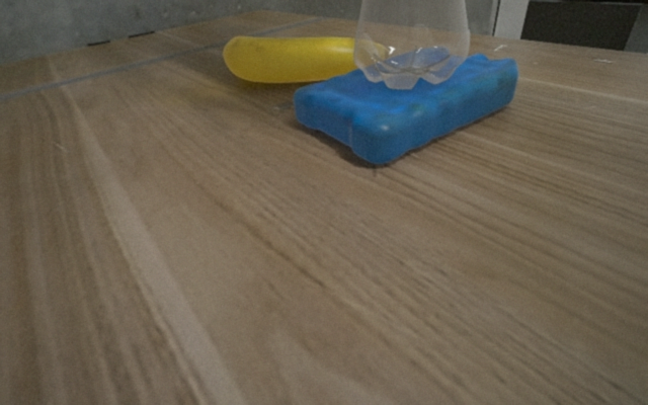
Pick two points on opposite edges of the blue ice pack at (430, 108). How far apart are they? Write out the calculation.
Physical size ≈ 13.3 cm
Opposite edges: (304, 124), (513, 98)
Size in the image = √((513 - 304)² + (124 - 98)²) = 211 px
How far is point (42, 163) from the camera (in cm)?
22.7
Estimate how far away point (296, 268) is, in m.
0.132
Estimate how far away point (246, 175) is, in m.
0.190
